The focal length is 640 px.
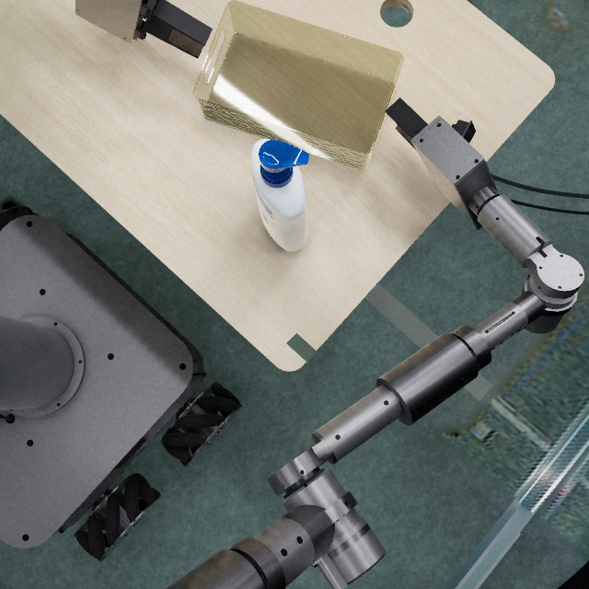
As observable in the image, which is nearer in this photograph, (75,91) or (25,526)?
(75,91)

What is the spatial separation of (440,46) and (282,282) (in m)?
0.427

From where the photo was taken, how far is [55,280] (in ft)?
4.139

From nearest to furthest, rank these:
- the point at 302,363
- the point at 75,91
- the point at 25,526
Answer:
1. the point at 302,363
2. the point at 75,91
3. the point at 25,526

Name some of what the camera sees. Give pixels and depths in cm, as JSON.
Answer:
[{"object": "white pump bottle", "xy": [276, 216], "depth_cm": 76.0}, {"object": "translucent storage bin", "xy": [269, 72], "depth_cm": 95.6}]

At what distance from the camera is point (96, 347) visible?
1.242 m

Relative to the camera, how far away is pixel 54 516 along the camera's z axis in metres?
1.198

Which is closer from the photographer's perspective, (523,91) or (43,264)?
(523,91)

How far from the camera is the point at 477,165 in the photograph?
720mm

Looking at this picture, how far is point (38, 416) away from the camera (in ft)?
3.979

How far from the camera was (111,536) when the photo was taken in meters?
1.287

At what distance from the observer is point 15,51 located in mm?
973

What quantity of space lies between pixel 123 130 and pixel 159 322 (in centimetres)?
41.8

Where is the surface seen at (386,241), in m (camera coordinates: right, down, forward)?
(0.132, -0.076, 0.923)

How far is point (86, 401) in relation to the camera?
1.227 m

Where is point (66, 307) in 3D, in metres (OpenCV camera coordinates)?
(-0.443, 0.026, 1.253)

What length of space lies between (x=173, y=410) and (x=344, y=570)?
0.816 meters

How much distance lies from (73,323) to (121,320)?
0.093m
